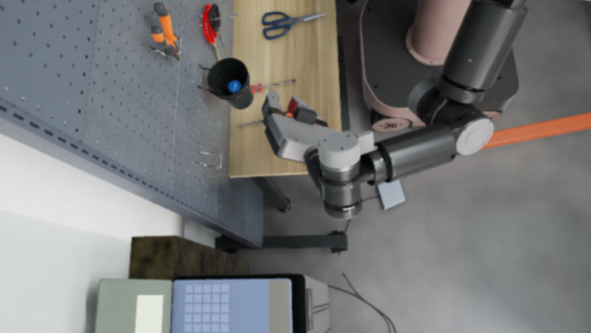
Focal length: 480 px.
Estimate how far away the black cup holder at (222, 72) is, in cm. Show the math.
Physical size: about 9.0 cm
Opposite edges: (208, 78), (248, 78)
Apparent size = 248 - 208 = 40 px
Depth = focal length * physical size / apparent size = 480 * 9.0 / 40 = 108.0 cm
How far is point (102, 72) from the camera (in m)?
0.655
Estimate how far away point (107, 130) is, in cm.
66.0
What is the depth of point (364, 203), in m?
1.822
